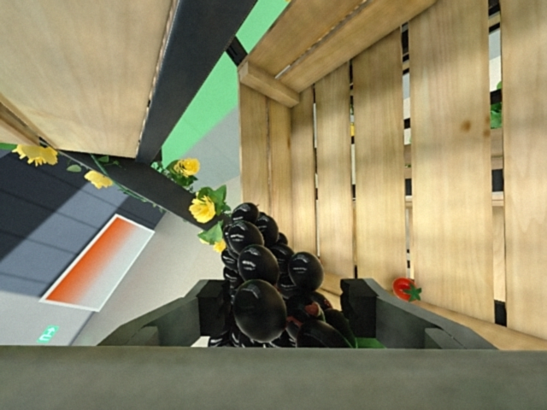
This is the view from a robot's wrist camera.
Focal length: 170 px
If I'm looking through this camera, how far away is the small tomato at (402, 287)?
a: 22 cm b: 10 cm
a

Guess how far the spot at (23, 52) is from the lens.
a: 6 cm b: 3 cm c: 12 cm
a

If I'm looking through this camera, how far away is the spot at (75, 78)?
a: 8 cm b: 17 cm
a

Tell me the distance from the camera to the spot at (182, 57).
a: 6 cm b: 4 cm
a

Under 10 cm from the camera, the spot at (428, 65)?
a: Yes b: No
b

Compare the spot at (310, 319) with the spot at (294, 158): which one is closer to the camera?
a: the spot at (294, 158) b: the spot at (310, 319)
b

